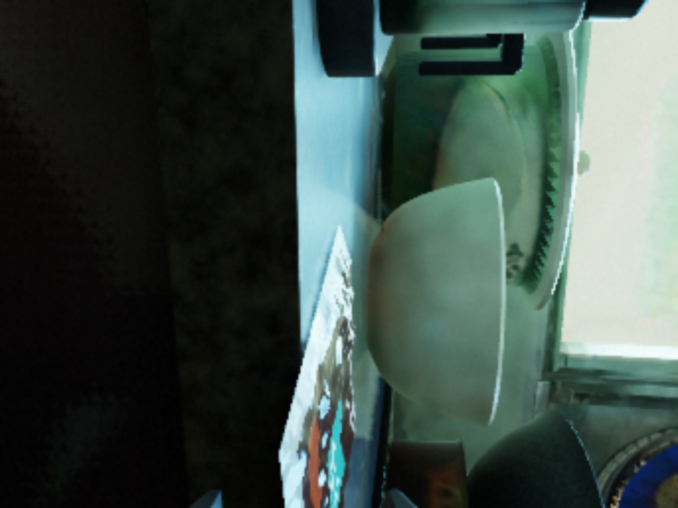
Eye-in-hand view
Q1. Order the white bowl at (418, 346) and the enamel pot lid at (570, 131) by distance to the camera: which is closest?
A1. The white bowl.

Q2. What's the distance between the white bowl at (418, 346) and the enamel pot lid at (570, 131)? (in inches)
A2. Approximately 8.0 inches.

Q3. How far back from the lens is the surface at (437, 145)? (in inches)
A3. Approximately 19.5 inches.

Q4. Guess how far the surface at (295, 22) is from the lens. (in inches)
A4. Approximately 6.4 inches.

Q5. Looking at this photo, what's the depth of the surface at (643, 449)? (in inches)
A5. Approximately 33.7 inches.

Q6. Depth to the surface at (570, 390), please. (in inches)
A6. Approximately 31.9 inches.

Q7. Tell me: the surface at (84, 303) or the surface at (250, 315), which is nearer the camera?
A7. The surface at (250, 315).

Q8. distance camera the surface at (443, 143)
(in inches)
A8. Approximately 19.4 inches.

